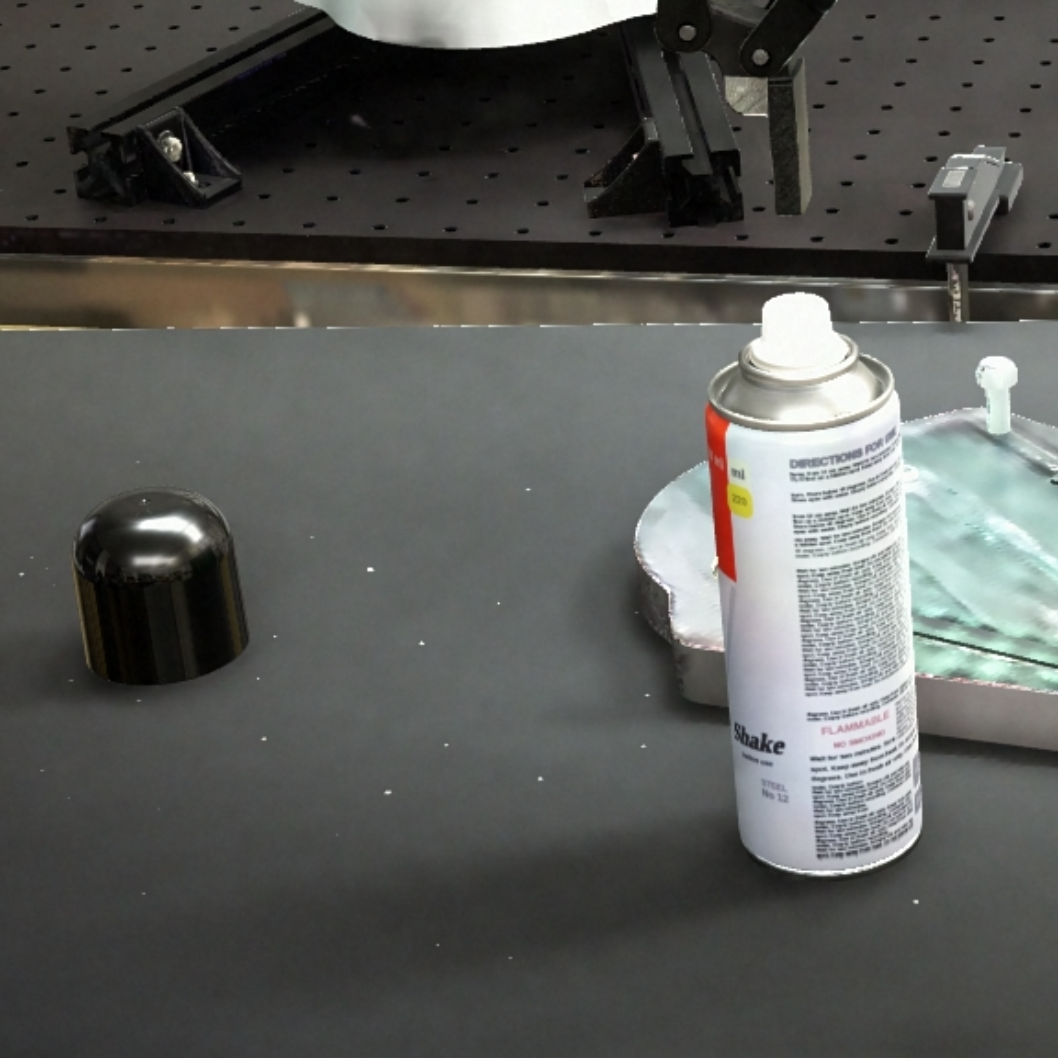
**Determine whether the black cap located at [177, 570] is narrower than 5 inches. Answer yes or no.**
Yes.

